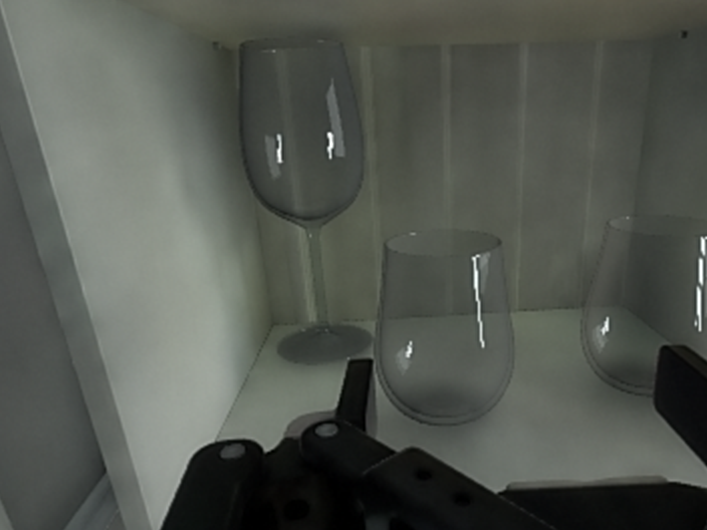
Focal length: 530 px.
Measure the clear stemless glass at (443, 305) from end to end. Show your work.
Actual span ≈ 12.7 cm
Opposite edges: (443, 228), (443, 425)
Apparent span = 425 − 228 = 197 px
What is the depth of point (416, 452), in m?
0.095
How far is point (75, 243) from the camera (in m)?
0.193
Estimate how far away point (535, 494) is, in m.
0.094
